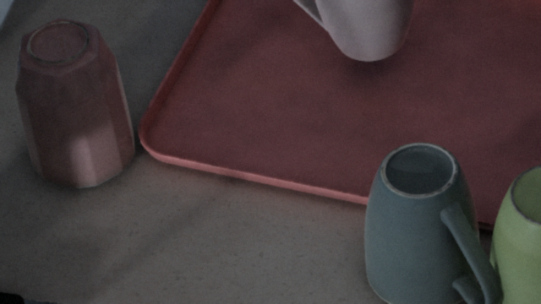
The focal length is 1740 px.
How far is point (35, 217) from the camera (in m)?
1.299
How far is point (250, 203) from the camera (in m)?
1.290
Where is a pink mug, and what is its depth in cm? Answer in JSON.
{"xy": [82, 62], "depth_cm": 125.1}
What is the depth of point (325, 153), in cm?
131.5
